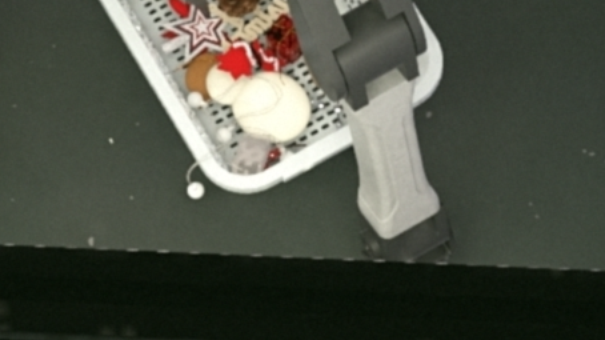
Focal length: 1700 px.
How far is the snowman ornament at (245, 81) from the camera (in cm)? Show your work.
Actual size ≈ 13.5 cm
Edges: (206, 53), (306, 125)
Size in pixels = √((306 - 206)² + (125 - 53)²) = 123 px
Distance = focal length · actual size / size in pixels = 1700 · 13.5 / 123 = 186.6 cm
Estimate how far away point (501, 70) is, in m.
1.811
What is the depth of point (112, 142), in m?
1.813
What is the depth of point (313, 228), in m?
1.780
